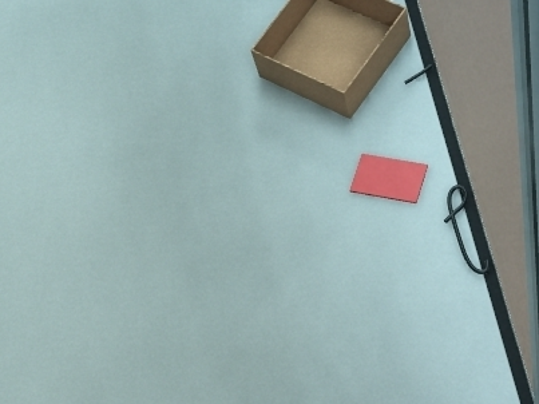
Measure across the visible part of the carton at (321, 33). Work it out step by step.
Physical span ≈ 18.6 cm
Opposite edges: (283, 6), (381, 77)
Span in the image = sqrt((381 - 283)^2 + (77 - 6)^2) = 121 px
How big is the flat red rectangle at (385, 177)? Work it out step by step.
Physical span ≈ 9.9 cm
Opposite edges: (356, 172), (422, 184)
Span in the image = sqrt((422 - 356)^2 + (184 - 172)^2) = 67 px
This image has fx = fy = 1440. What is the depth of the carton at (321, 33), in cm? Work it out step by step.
Depth = focal length * physical span / span in the image = 1440 * 18.6 / 121 = 221.4 cm
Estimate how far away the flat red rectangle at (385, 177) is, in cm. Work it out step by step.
Depth = focal length * physical span / span in the image = 1440 * 9.9 / 67 = 212.8 cm
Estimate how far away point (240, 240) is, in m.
2.109
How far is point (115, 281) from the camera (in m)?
2.129
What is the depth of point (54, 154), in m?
2.260
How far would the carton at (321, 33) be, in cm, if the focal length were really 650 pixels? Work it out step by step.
Depth = focal length * physical span / span in the image = 650 * 18.6 / 121 = 99.9 cm
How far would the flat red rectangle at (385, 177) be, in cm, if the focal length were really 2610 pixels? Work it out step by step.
Depth = focal length * physical span / span in the image = 2610 * 9.9 / 67 = 385.7 cm
